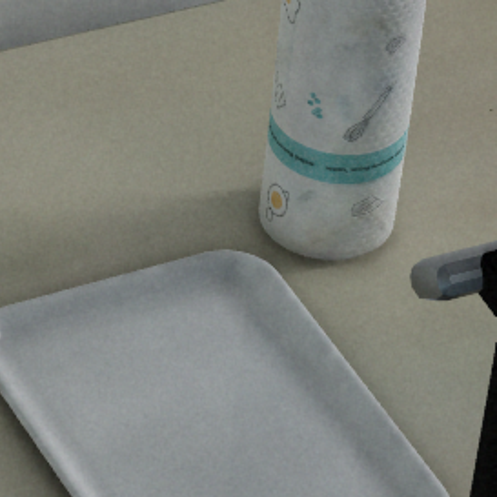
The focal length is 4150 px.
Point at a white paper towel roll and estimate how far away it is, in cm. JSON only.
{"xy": [343, 128], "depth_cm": 240.2}
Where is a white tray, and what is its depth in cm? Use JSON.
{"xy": [243, 490], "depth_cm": 231.7}
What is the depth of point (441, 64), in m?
2.616
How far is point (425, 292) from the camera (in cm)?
175.3
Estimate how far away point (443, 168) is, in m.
2.539
